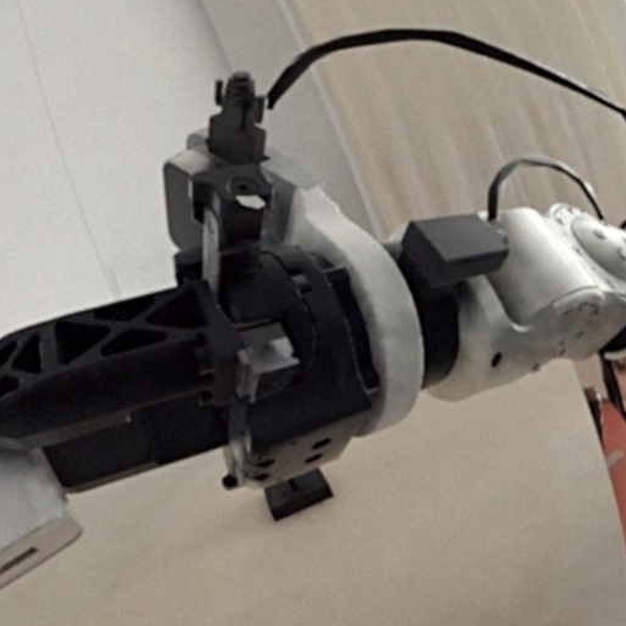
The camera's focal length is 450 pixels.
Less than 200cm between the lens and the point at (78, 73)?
yes
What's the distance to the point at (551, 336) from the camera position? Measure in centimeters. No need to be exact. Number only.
13
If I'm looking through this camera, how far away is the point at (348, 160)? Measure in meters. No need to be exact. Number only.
1.66
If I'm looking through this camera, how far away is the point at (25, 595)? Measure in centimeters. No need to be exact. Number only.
33
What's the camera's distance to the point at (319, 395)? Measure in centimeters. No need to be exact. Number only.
10
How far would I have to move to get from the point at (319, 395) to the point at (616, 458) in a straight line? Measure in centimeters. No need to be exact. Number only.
153
